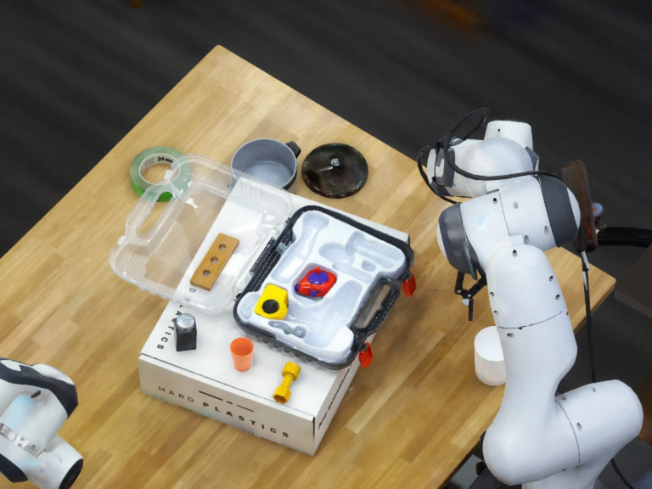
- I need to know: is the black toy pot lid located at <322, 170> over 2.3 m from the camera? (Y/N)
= Y
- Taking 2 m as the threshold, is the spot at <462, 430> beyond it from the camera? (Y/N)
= Y
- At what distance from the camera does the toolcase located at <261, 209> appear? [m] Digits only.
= 4.64
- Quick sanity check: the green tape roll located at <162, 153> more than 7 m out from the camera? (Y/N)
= N
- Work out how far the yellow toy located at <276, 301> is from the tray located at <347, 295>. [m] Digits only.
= 0.13
